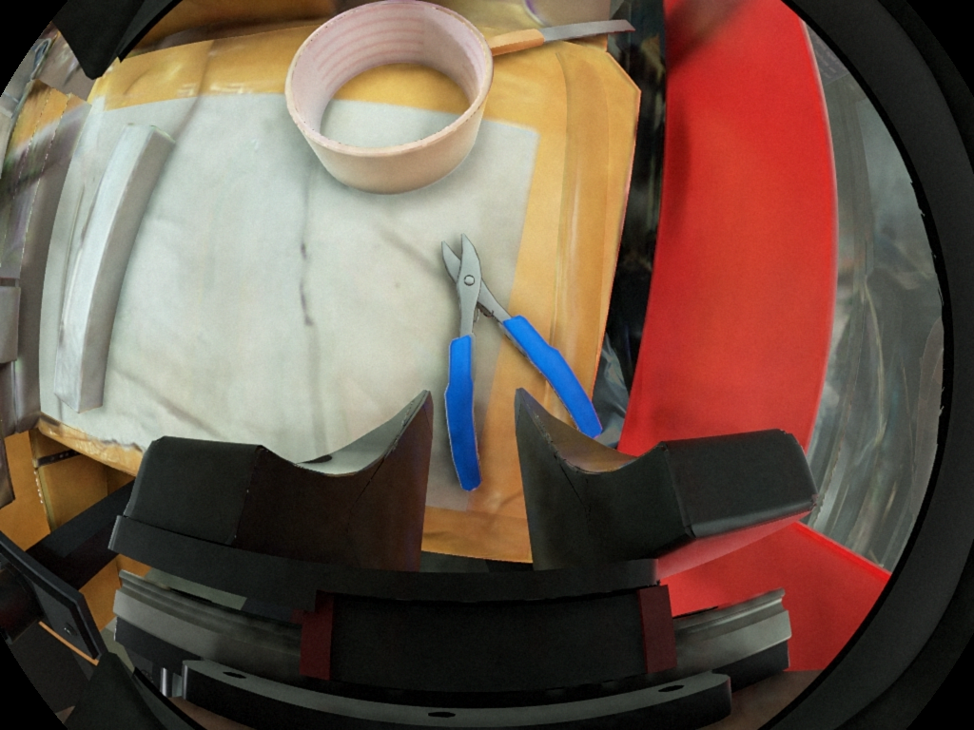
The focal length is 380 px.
**If we only count the gripper's forward direction, how far is the tape roll seen at (377, 43) from the fingertips, in millimeters? Just the number.**
131

**If we only count the gripper's forward direction, how far is the light grey block seen at (140, 143) from the fingertips, in millimeters? Just the number.**
90

**If we only count the gripper's forward direction, how far is pixel (709, 86) from the fingertips, in millimeters? Just the number.**
131

**If we only count the gripper's forward direction, how far is the silver file seen at (495, 44) from the fingertips, in millimeters? Just the number.**
145

**If we only count the gripper's forward direction, how far is the blue handled pliers seen at (571, 387) from the fingertips, in millimeters? Just the number.**
22

**If we only count the gripper's forward direction, how far is pixel (453, 420) from the fingertips, in millimeters? Just the number.**
7

**On which side, left or right, of the fingers is the tape roll seen at (377, 43)?**
left

**Q: how far are the fingertips from pixel (251, 15), in millimeters? Just the number.**
281

